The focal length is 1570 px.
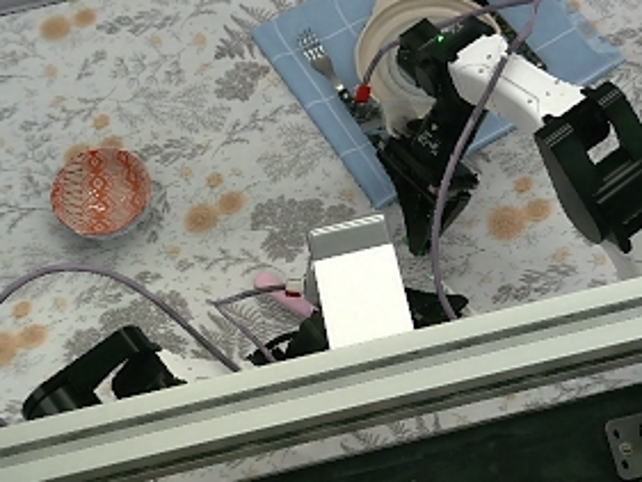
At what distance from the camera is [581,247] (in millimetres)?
1827

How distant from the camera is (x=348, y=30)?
79.00 inches

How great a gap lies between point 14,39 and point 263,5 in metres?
0.33

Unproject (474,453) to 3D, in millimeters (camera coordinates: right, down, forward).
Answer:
(169, 234, 1733)

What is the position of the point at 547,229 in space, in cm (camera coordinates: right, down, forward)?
(26.6, -1.3, 184.4)

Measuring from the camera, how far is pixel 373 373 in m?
0.71

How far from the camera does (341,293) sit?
2.480 ft

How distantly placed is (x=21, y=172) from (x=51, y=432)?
1.30 meters

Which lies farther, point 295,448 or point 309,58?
point 309,58

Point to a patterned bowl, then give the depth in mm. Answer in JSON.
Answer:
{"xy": [103, 181], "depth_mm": 1932}

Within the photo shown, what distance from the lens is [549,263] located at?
1.82 m

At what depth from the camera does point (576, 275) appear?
1.81 m

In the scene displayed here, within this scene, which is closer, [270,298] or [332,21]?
[270,298]

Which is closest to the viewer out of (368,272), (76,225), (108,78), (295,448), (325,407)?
(325,407)

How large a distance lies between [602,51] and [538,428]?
500mm

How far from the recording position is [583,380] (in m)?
1.75

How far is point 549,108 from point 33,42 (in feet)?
2.80

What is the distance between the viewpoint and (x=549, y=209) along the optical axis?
73.08 inches
